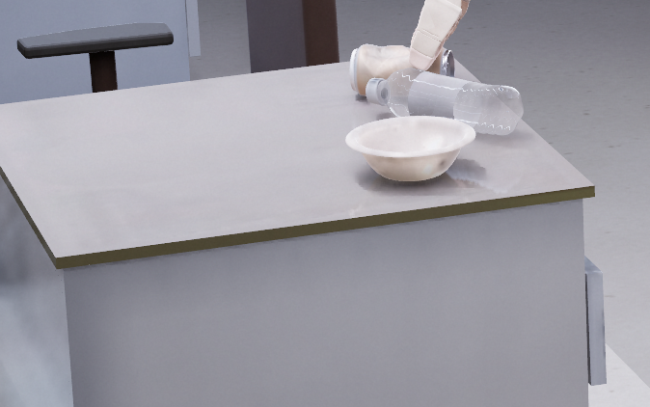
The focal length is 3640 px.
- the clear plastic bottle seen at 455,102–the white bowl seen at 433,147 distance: 0.09 metres
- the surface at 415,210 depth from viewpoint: 4.09 metres
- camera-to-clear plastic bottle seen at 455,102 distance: 4.32 metres
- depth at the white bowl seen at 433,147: 4.25 metres
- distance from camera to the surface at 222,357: 4.08 metres
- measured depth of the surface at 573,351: 4.19 metres
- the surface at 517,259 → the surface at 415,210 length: 0.14 metres
